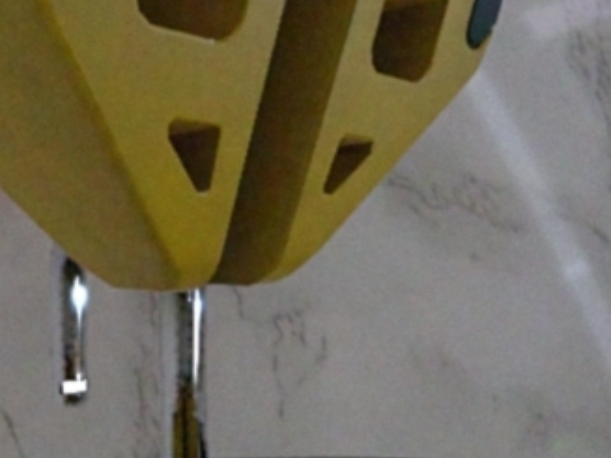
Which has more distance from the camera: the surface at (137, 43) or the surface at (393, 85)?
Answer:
Probably the surface at (393, 85).
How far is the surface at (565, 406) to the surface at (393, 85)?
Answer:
It comes to 150 mm.
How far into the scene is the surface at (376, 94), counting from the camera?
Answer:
Approximately 70 mm.
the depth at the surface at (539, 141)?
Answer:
About 211 mm from the camera.
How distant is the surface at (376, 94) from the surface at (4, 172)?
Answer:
It comes to 36 mm.
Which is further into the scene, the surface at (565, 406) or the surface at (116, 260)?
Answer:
My answer is the surface at (565, 406).
